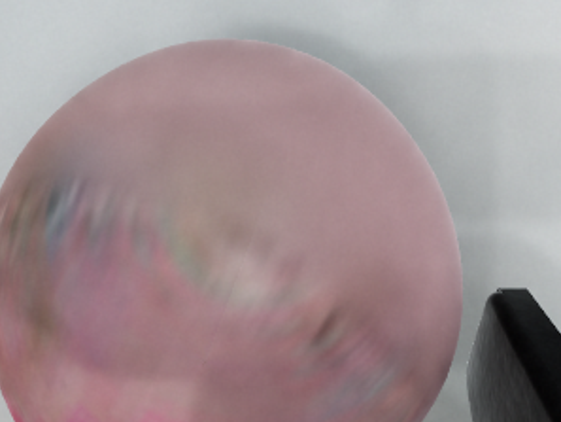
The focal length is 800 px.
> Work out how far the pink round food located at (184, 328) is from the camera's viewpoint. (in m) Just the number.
0.094
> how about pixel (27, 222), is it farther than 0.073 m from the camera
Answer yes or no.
yes
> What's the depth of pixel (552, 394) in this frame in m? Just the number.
0.103
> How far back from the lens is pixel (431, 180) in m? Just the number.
0.114
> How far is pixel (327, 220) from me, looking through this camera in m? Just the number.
0.098
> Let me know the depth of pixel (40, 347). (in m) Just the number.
0.100
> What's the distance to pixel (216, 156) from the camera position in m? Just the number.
0.096
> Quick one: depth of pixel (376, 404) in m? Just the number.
0.105
